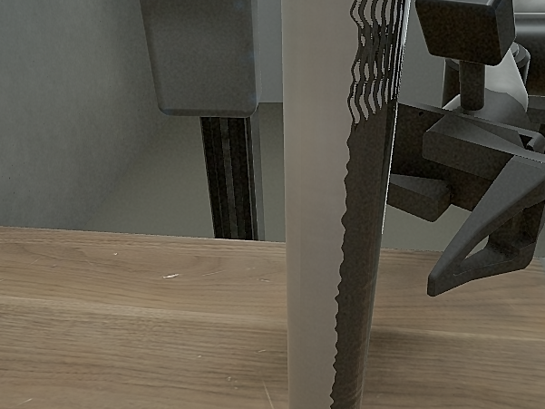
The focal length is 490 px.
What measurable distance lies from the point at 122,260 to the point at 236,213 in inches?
22.40

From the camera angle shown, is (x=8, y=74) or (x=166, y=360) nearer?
(x=166, y=360)

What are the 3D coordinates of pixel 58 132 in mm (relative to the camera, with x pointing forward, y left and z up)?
(1838, 810, 271)

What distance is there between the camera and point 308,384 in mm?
262

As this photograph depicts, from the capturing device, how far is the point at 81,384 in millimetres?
377

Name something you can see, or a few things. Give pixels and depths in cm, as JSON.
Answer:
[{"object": "long white roll", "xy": [349, 54], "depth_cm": 16.2}]

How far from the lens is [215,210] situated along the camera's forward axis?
104.8 centimetres

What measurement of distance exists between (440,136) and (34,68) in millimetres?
1728

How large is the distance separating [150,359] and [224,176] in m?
0.647

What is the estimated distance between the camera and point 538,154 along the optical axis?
0.249m

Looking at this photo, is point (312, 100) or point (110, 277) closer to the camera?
point (312, 100)

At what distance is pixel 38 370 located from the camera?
1.275 feet

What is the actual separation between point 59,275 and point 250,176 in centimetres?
56.2

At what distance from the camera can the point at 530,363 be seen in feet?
1.247

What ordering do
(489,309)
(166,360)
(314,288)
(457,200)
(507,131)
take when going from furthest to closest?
(489,309)
(166,360)
(457,200)
(507,131)
(314,288)

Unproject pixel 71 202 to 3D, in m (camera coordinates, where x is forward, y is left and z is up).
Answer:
(1.948, 0.809, 0.007)

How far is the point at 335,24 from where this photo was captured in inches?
6.19

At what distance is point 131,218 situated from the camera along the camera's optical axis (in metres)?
2.100
